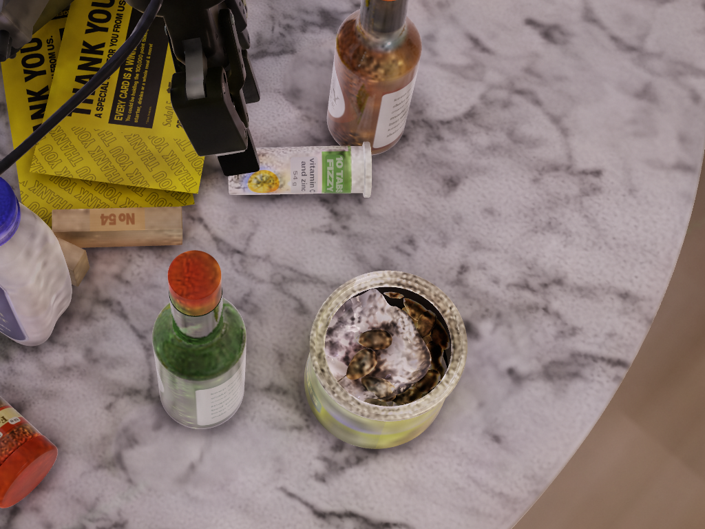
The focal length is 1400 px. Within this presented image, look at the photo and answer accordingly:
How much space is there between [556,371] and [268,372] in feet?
0.561

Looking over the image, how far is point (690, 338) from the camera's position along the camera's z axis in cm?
166.3

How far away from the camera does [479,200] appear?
876 mm

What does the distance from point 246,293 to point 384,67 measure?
15.9 centimetres

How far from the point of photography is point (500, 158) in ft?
2.916

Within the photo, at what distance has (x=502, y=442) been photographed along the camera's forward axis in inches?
32.06

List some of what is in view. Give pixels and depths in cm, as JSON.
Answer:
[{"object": "wooden block", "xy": [133, 221], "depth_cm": 82.2}, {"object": "brown sauce bottle", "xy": [363, 97], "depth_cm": 81.5}, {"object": "green bottle", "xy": [187, 372], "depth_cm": 71.4}, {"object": "small white cylinder", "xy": [323, 171], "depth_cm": 84.2}]

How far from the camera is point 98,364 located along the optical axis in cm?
81.4

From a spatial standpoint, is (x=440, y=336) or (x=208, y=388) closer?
(x=208, y=388)

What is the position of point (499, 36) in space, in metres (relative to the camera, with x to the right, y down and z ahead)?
(0.097, -0.151, 0.925)

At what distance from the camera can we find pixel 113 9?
2.965ft

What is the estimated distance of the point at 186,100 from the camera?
70.2 cm

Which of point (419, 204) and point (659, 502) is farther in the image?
point (659, 502)

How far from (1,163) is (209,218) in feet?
0.779

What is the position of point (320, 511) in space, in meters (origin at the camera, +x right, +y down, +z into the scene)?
(-0.018, 0.139, 0.790)

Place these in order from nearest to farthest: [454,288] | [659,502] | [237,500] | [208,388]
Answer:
[208,388], [237,500], [454,288], [659,502]

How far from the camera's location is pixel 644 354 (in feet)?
5.415

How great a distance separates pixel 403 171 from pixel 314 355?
17.0 cm
